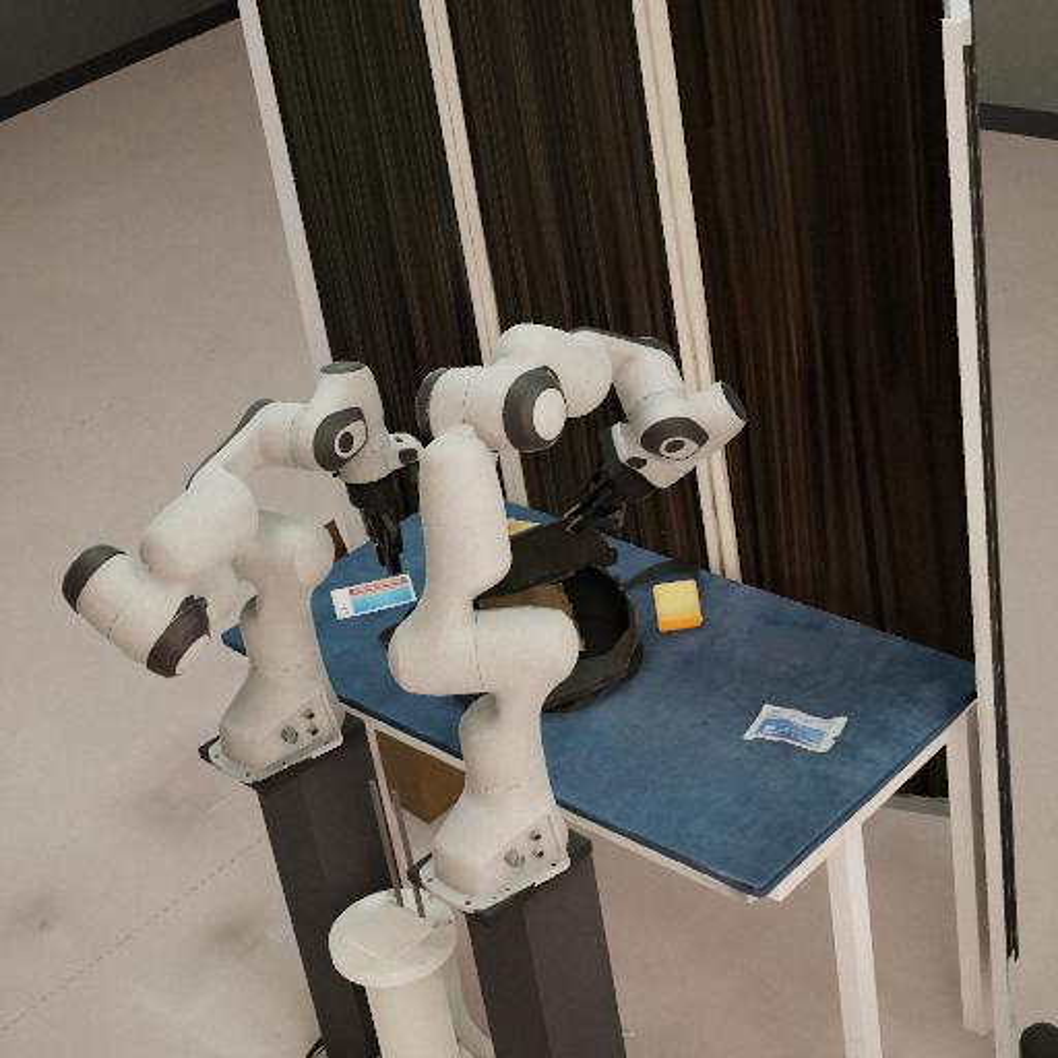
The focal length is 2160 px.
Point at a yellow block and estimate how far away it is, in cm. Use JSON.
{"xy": [674, 612], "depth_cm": 349.5}
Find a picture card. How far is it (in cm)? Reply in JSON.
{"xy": [344, 600], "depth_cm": 372.8}
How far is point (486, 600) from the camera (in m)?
3.635
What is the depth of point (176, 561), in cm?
288.7
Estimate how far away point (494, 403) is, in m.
2.793
